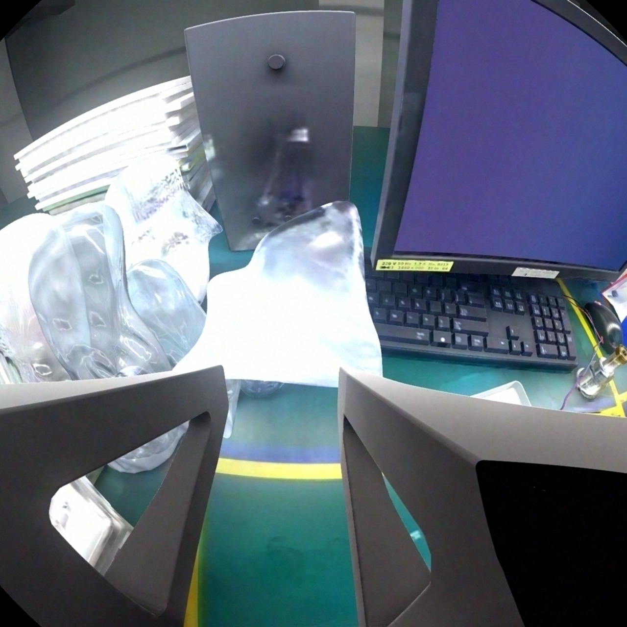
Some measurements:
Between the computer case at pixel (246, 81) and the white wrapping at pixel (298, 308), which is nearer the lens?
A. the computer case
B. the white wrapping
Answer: B. the white wrapping
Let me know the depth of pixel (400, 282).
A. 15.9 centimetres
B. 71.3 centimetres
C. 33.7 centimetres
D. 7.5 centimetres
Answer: C. 33.7 centimetres
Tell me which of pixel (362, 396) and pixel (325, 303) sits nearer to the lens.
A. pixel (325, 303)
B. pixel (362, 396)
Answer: B. pixel (362, 396)
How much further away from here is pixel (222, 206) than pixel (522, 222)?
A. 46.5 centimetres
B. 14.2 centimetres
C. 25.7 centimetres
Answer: B. 14.2 centimetres
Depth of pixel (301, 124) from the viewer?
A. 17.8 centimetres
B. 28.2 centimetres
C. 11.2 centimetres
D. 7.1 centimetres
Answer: B. 28.2 centimetres
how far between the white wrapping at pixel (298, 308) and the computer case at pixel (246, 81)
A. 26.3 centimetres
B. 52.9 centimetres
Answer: A. 26.3 centimetres
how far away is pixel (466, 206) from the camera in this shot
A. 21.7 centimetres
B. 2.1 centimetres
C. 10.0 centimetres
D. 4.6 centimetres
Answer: A. 21.7 centimetres
